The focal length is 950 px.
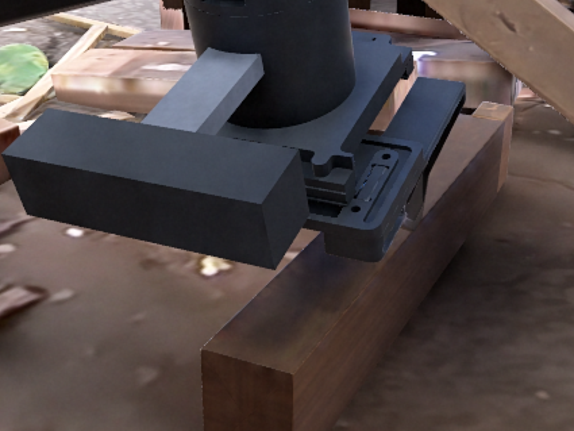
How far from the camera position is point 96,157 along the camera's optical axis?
283 millimetres

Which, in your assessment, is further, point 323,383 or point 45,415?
point 45,415

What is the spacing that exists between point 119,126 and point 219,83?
36 mm

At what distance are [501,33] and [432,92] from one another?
12.07 inches

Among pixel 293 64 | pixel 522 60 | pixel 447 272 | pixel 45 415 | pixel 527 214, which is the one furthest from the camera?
pixel 522 60

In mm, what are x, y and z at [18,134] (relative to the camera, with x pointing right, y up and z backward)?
(-184, 55, -650)

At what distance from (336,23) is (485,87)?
39.8cm

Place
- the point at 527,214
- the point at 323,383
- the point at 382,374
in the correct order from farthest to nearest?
the point at 527,214 → the point at 382,374 → the point at 323,383

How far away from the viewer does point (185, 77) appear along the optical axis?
31.1 cm

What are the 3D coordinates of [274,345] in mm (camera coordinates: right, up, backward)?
(-5, -50, -364)

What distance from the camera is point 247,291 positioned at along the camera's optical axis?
516 mm

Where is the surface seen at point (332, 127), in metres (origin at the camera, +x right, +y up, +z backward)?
(0.016, 0.031, -0.332)

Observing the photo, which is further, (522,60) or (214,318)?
(522,60)

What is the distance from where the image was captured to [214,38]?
1.047ft

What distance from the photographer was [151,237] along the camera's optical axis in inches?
11.30

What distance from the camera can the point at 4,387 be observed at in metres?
0.429

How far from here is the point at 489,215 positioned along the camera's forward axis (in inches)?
23.51

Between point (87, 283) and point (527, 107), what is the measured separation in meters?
0.396

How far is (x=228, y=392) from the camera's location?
36.5 cm

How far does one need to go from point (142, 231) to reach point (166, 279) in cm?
24.2

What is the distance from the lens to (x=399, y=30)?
752 mm

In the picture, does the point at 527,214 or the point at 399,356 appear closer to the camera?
the point at 399,356

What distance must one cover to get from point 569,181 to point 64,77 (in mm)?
416
